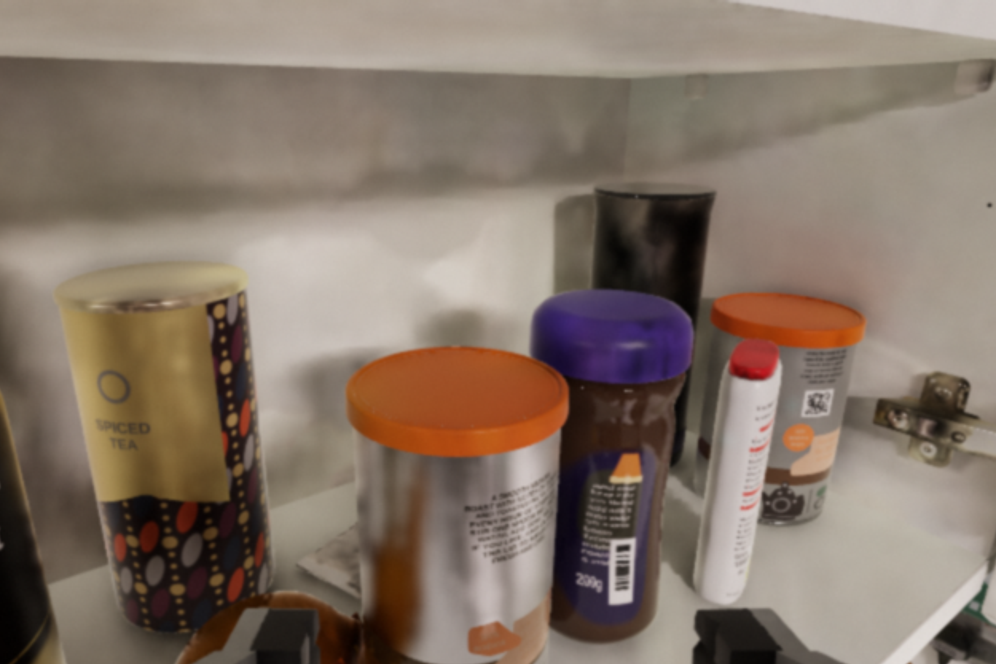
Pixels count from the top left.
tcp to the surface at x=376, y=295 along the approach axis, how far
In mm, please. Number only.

265

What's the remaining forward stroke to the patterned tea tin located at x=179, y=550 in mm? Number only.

138

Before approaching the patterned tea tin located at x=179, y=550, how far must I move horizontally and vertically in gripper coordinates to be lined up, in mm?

left 126, then down 47

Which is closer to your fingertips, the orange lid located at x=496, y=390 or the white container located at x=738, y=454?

orange lid

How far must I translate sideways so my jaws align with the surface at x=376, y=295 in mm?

left 53

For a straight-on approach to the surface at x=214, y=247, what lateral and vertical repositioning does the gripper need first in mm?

left 127, then up 79

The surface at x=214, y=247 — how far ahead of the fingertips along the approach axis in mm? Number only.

207

